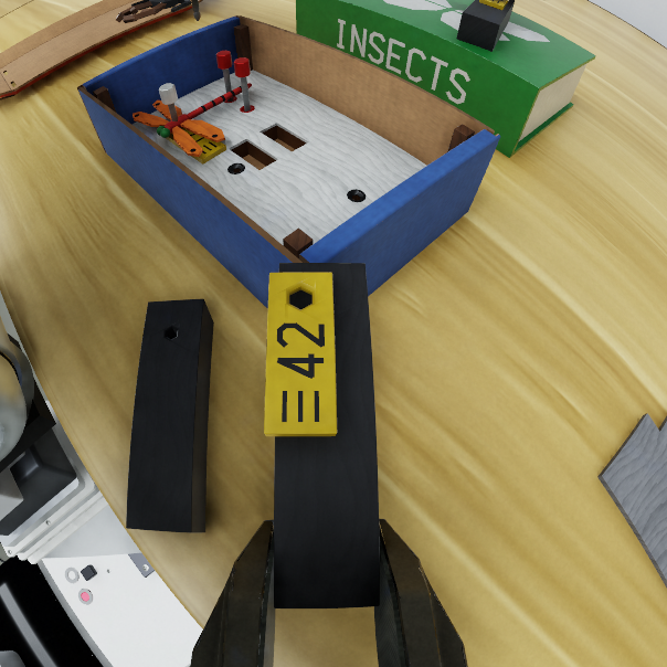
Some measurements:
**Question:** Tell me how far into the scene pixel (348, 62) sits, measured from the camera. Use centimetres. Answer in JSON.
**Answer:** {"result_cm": 21.2}

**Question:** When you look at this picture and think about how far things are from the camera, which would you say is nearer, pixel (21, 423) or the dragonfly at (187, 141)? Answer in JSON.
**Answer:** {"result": "pixel (21, 423)"}

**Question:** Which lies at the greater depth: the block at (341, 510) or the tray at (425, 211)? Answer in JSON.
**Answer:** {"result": "tray"}

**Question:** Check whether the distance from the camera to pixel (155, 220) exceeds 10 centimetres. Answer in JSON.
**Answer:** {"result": true}

